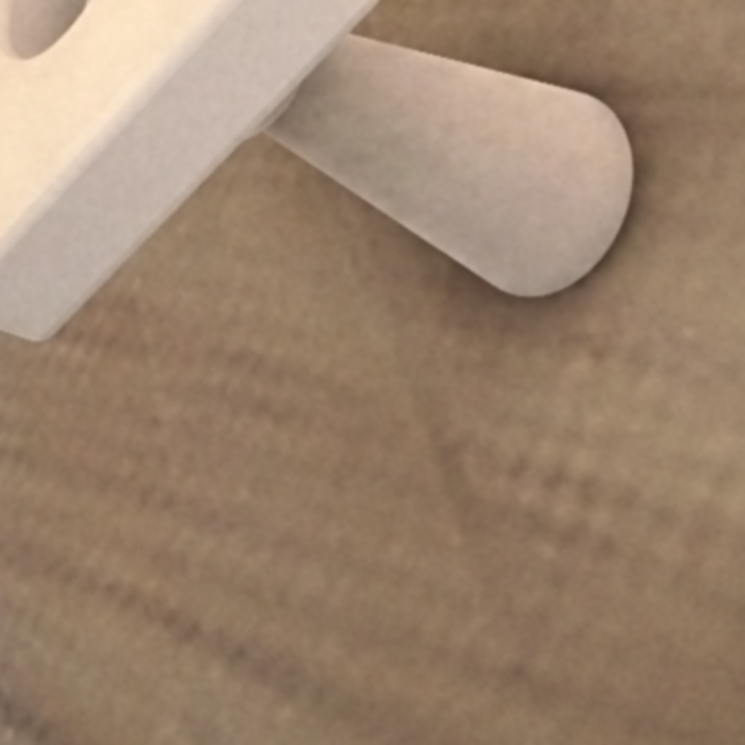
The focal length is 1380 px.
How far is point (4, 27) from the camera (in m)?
0.119
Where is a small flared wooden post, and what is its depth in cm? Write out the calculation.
Position in the image: (496, 214)
Edges: (406, 227), (498, 72)
Apparent span = √((498 − 406)² + (227 − 72)²) = 180 px
Real span ≈ 1.9 cm
Depth = focal length × real span ÷ apparent span = 1380 × 1.9 ÷ 180 = 14.6 cm
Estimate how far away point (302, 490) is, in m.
0.177
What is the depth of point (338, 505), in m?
0.172
